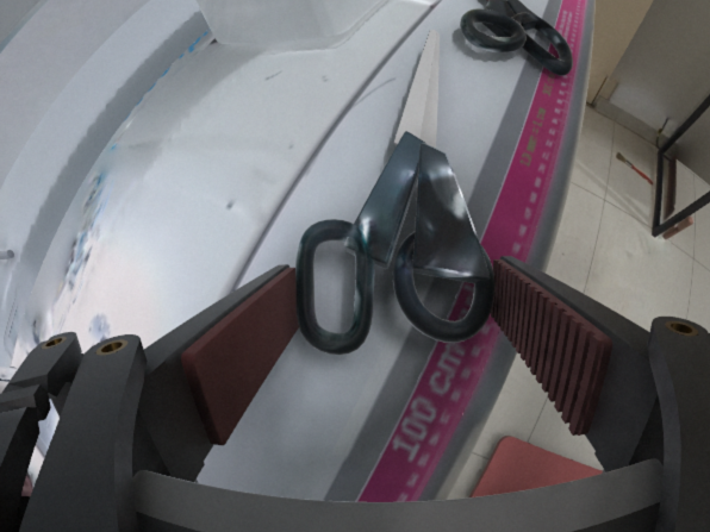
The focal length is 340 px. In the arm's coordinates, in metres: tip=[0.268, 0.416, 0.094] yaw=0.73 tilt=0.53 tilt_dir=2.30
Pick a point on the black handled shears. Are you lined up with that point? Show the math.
Black handled shears: pixel (505, 19)
Spot straight below the gripper: (396, 296)
Offset right in the image ≈ 0.085 m
Offset up in the image ≈ 0.185 m
Image right, in the arm's axes = (cos(yaw), sin(yaw)) = (cos(0.73), sin(0.73)) = (0.745, 0.667)
Image up, in the arm's axes = (-sin(yaw), cos(yaw)) = (-0.667, 0.745)
Move = offset right × image right + offset up × image up = 0.085 × (0.745, 0.667) + 0.185 × (-0.667, 0.745) = (-0.060, 0.195) m
Goal = tip + move = (0.268, 0.416) + (-0.060, 0.195) = (0.208, 0.611) m
Distance to move = √((-0.060)² + 0.195²) = 0.204 m
Lined up (within 0.02 m)? 0.204 ≥ 0.02, so no
